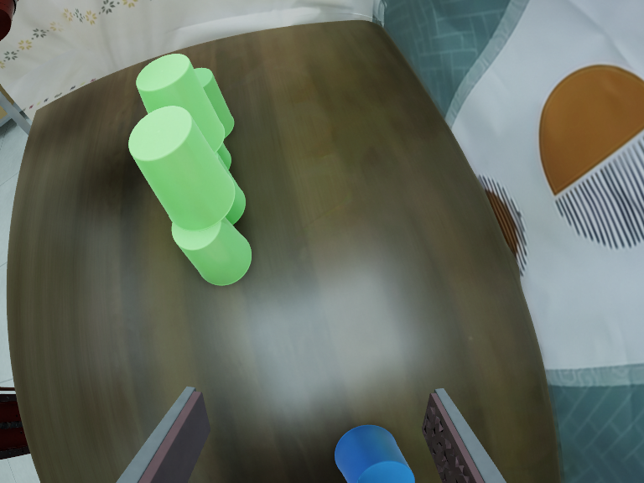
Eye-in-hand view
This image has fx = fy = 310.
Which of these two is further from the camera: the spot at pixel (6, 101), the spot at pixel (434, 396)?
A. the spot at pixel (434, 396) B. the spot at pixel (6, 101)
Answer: B.
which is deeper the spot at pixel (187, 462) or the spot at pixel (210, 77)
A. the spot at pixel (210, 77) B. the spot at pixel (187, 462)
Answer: A.
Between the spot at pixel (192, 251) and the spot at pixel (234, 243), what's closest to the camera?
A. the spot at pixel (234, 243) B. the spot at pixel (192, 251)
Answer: B.
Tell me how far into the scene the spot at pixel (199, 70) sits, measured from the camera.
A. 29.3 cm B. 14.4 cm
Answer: A.
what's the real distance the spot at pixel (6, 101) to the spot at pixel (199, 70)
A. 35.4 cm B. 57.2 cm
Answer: B.
